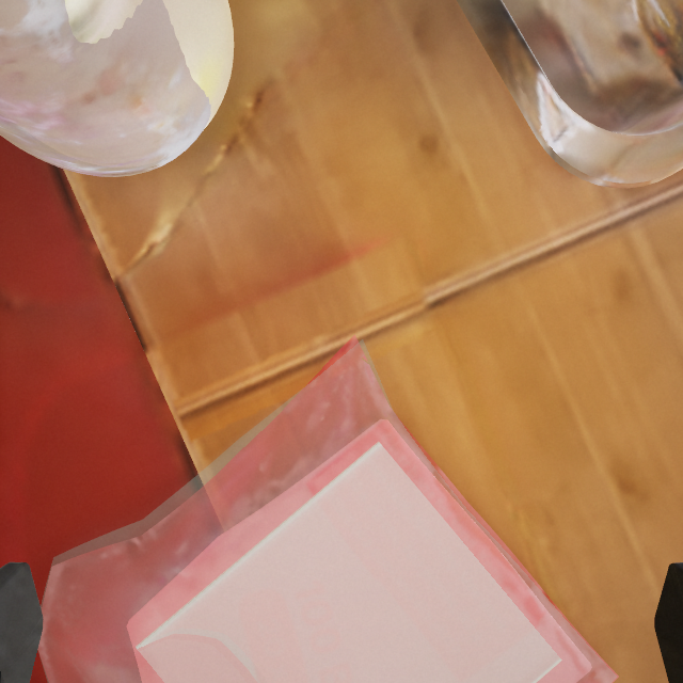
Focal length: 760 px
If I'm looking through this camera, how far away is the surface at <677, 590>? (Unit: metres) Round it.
0.12

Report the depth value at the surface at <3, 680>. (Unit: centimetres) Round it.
11

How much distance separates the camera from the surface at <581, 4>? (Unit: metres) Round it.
0.31

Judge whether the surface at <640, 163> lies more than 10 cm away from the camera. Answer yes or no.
Yes

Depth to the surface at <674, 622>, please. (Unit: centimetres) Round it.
12

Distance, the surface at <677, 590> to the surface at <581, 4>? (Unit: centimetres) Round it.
27

